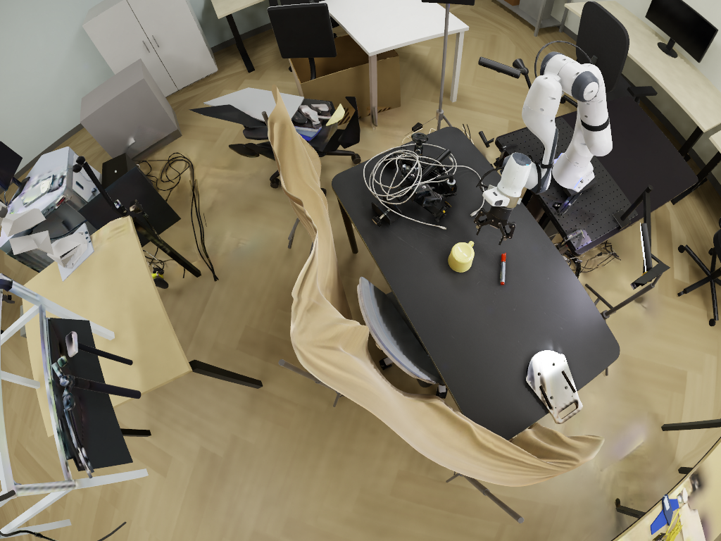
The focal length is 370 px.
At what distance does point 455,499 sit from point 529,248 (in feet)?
4.407

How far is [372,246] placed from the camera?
1.478 meters

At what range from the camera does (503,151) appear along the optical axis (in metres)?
1.589

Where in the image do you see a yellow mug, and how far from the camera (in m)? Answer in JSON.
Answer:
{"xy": [459, 261], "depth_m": 1.329}

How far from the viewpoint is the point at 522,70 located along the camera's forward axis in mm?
1415

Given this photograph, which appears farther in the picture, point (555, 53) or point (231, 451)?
point (231, 451)

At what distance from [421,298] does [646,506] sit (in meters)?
2.003

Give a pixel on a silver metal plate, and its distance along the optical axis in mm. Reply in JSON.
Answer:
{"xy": [555, 389], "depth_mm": 1172}

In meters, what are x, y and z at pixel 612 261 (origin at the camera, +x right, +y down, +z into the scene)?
(1.667, -0.058, 2.072)

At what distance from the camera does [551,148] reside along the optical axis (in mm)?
1066

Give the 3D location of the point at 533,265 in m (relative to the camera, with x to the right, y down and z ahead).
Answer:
(0.690, -0.018, 1.378)

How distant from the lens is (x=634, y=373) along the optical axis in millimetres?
1787

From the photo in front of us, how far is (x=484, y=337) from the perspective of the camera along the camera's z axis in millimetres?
1294

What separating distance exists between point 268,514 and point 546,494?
153.9cm

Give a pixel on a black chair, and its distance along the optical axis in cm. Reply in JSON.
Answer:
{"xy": [301, 34], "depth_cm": 205.2}

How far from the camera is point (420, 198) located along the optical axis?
4.661 feet

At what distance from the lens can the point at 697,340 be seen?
5.842ft

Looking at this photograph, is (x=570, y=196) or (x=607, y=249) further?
(x=607, y=249)

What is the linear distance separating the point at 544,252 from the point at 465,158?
56.0 centimetres
